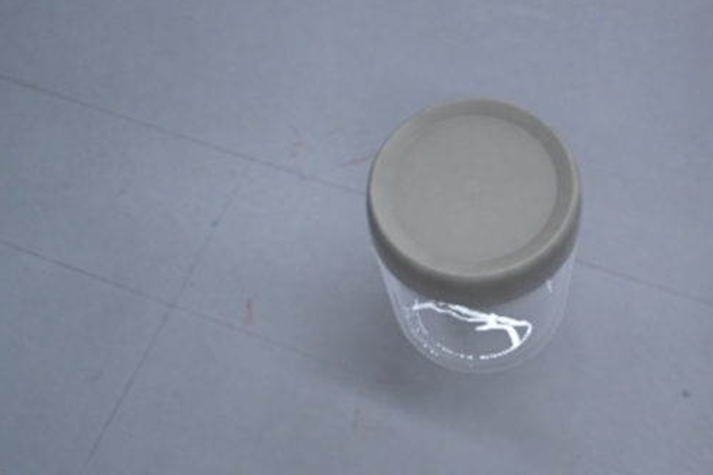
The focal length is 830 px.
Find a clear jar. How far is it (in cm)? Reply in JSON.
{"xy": [536, 318], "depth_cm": 34.0}
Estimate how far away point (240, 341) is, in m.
0.41
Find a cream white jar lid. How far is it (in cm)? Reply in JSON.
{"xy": [505, 211], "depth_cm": 30.6}
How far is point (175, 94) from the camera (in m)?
0.48
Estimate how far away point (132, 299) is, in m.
0.43
